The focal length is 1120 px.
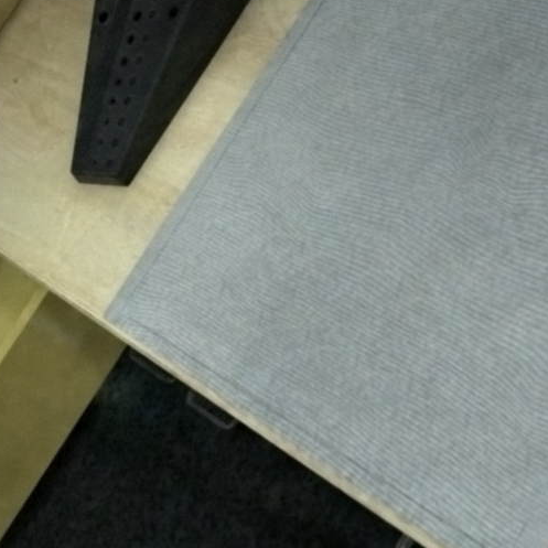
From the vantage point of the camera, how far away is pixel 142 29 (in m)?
0.83

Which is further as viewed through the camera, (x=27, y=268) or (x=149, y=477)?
(x=149, y=477)

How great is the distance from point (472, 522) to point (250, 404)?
0.534 feet

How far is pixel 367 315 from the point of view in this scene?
0.64 metres

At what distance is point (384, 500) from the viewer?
0.58 m

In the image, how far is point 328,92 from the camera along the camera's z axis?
737mm

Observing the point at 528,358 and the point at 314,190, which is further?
the point at 314,190

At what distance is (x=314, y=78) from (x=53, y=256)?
23.8cm

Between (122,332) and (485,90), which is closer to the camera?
(485,90)

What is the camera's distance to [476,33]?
688mm

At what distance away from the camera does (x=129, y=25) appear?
0.84m

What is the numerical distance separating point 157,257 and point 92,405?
1308mm

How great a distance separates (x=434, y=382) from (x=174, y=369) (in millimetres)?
188

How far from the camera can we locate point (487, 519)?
54.6 cm

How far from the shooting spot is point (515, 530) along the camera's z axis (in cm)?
53.6

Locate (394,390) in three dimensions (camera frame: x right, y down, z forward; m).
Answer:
(0.065, 0.063, 0.608)

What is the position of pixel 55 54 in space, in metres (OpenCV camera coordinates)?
(-0.186, -0.187, 0.949)
